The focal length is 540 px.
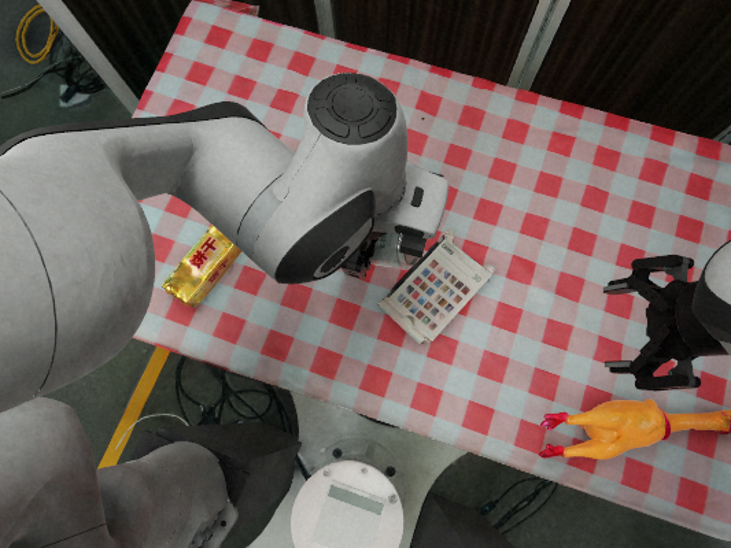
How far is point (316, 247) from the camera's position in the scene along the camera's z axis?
426 millimetres

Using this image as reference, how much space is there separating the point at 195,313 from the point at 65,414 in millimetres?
373

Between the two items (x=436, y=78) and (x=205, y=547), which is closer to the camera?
(x=205, y=547)

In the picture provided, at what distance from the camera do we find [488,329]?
2.726 ft

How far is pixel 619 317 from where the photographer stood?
0.832m

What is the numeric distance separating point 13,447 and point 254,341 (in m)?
0.419

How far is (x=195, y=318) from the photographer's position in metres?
0.848

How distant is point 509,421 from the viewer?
0.793m

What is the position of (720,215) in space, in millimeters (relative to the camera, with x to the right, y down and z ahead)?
(591, -97, 873)

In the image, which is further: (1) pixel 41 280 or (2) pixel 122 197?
(2) pixel 122 197

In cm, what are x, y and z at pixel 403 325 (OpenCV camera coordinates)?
(6.0, 8.0, 82.9)

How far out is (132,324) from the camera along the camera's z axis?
264 mm

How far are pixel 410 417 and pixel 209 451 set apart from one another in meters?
0.301

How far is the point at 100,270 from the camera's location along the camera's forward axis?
0.776 ft

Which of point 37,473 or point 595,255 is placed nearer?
point 37,473

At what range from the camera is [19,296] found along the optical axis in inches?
8.09

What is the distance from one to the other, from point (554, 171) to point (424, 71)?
292 millimetres
